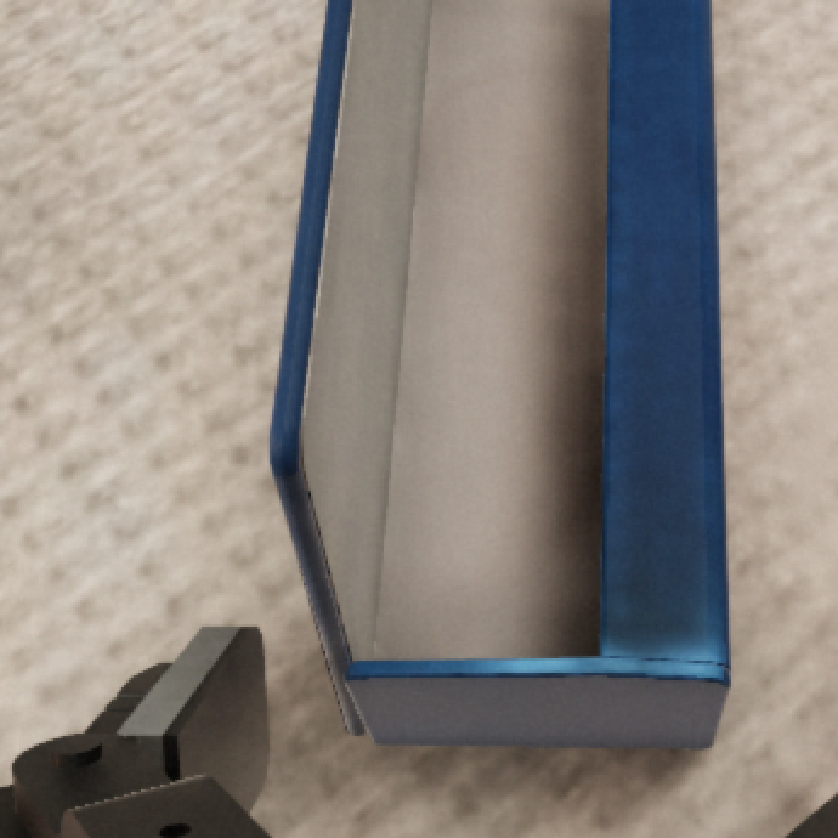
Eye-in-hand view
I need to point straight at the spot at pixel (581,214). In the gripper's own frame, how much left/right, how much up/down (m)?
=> Right 0.002m; up 0.058m.
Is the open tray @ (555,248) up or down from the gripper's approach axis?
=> Up.
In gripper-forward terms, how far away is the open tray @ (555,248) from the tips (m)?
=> Roughly 0.067m.
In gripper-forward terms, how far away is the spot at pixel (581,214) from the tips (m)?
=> Roughly 0.072m.
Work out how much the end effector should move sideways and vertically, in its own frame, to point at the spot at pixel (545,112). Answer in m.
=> Left 0.004m; up 0.075m.
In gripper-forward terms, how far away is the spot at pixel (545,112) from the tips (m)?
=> Roughly 0.086m.
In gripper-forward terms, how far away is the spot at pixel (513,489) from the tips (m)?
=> Roughly 0.038m.
